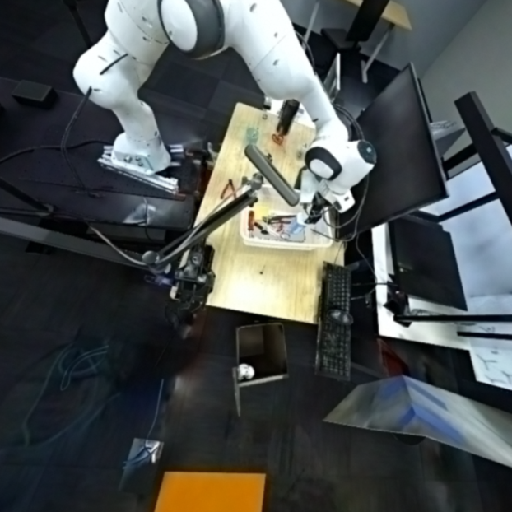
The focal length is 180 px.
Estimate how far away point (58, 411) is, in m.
1.060
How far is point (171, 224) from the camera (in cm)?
81.4
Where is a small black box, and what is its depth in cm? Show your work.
Location: (34, 90)
Opposite edges: (32, 106), (37, 83)
Apparent size = √((37 − 32)² + (106 − 83)²) = 24 px
Actual size ≈ 11.4 cm
Distance = focal length × actual size ÷ apparent size = 180 × 11.4 ÷ 24 = 85.5 cm
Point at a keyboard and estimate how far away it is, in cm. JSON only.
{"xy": [332, 294], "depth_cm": 79.5}
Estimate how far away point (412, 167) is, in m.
0.629
